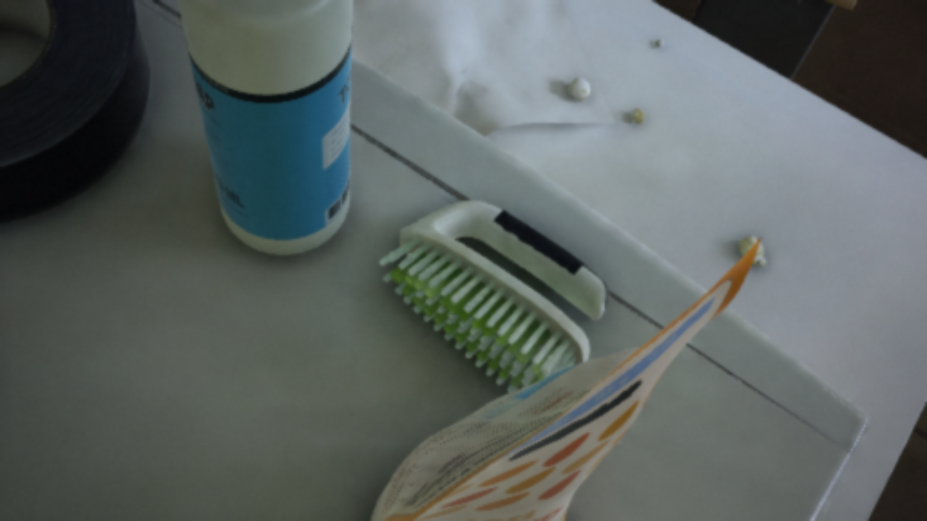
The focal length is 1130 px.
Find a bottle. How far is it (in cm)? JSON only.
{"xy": [272, 89], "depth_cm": 40.8}
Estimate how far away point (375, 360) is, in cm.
51.2
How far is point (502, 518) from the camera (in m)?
0.40
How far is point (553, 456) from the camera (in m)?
0.36
